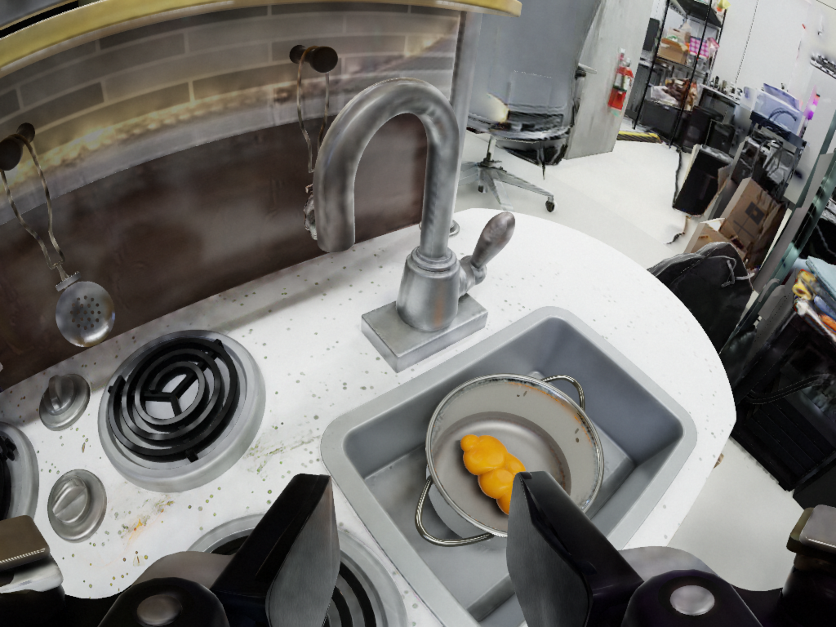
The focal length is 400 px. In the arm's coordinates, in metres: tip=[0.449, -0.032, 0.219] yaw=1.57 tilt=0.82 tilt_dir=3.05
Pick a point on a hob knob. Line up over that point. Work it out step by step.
Hob knob: pixel (72, 502)
Spot straight below the gripper: (395, 591)
Error right in the picture ≈ -0.210 m
Error up in the picture ≈ 0.012 m
Picture right, in the arm's axes = (cos(yaw), sin(yaw)) = (cos(1.57), sin(1.57)) = (0.001, 1.000)
Picture up, in the arm's axes = (-sin(yaw), cos(yaw)) = (-1.000, 0.001)
Move = error right × picture right + error up × picture up = -0.210 × (0.001, 1.000) + 0.012 × (-1.000, 0.001) = (-0.012, -0.210) m
Goal = tip + move = (0.449, -0.032) + (-0.012, -0.210) = (0.437, -0.242) m
Length of the move = √((-0.012)² + (-0.210)²) = 0.210 m
Lined up before the move (within 0.02 m)? 0.210 ≥ 0.02, so no
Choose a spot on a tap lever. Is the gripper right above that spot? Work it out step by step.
Tap lever: pixel (504, 221)
Spot straight below the gripper: (395, 591)
Error right in the picture ≈ 0.064 m
Error up in the picture ≈ 0.210 m
Picture right, in the arm's axes = (cos(yaw), sin(yaw)) = (cos(1.57), sin(1.57)) = (0.001, 1.000)
Picture up, in the arm's axes = (-sin(yaw), cos(yaw)) = (-1.000, 0.001)
Move = error right × picture right + error up × picture up = 0.064 × (0.001, 1.000) + 0.210 × (-1.000, 0.001) = (-0.210, 0.064) m
Goal = tip + move = (0.449, -0.032) + (-0.210, 0.064) = (0.239, 0.032) m
Length of the move = √((-0.210)² + 0.064²) = 0.220 m
Lined up (within 0.02 m)? 0.220 ≥ 0.02, so no
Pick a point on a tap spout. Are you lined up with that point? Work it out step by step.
Tap spout: pixel (337, 151)
Spot straight below the gripper: (395, 591)
Error right in the picture ≈ -0.036 m
Error up in the picture ≈ 0.138 m
Picture right, in the arm's axes = (cos(yaw), sin(yaw)) = (cos(1.57), sin(1.57)) = (0.001, 1.000)
Picture up, in the arm's axes = (-sin(yaw), cos(yaw)) = (-1.000, 0.001)
Move = error right × picture right + error up × picture up = -0.036 × (0.001, 1.000) + 0.138 × (-1.000, 0.001) = (-0.138, -0.036) m
Goal = tip + move = (0.449, -0.032) + (-0.138, -0.036) = (0.311, -0.068) m
Length of the move = √((-0.138)² + (-0.036)²) = 0.143 m
Lined up (within 0.02 m)? 0.143 ≥ 0.02, so no
